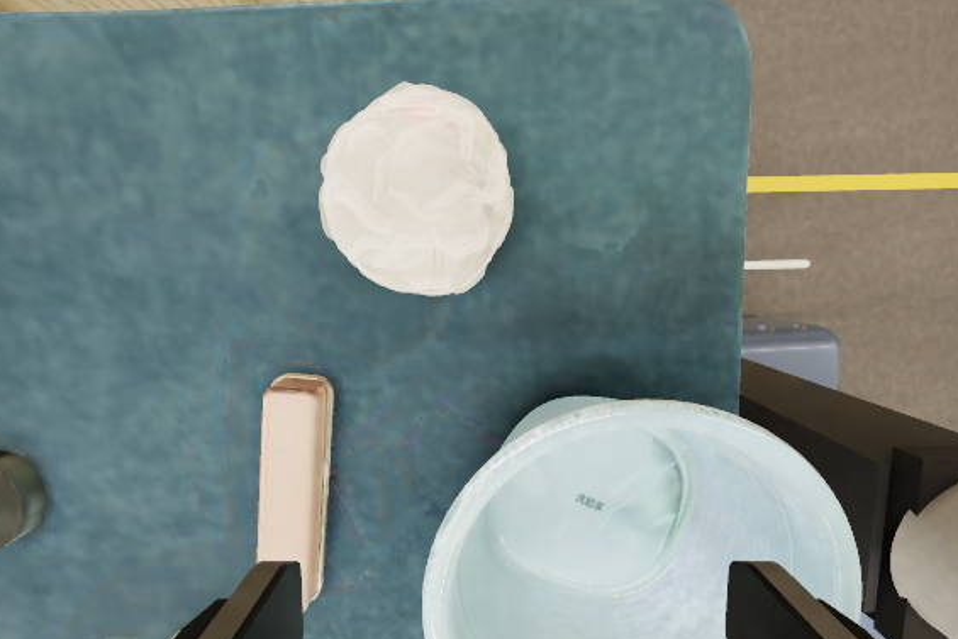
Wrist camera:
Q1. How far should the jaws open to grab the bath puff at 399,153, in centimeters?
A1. 11.9 centimeters

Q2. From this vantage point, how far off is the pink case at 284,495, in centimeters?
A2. 26.1 centimeters

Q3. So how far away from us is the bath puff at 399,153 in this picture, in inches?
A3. 6.8 inches

